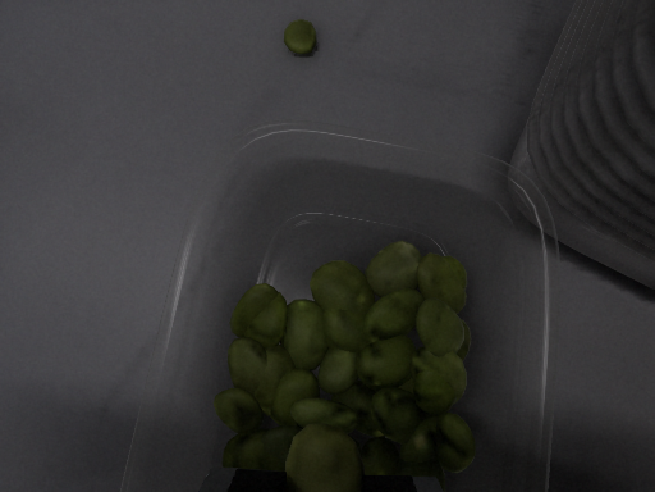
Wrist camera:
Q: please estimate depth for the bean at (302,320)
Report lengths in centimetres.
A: 14.7
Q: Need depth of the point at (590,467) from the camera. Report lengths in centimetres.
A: 15.5
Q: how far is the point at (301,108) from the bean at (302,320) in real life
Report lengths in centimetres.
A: 8.8
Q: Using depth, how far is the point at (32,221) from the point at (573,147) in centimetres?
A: 18.6
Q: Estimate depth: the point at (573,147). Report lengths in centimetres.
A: 10.8
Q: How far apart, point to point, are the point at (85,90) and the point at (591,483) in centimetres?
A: 25.1
